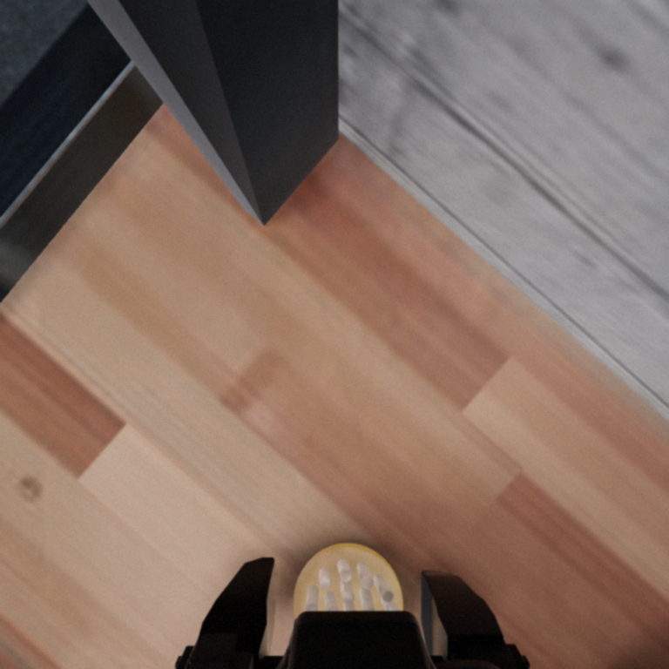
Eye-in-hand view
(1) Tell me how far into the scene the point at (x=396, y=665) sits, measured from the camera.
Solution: 0.09 meters
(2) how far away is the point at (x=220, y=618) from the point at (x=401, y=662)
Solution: 0.07 meters
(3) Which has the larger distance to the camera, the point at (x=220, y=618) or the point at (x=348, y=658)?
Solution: the point at (x=220, y=618)
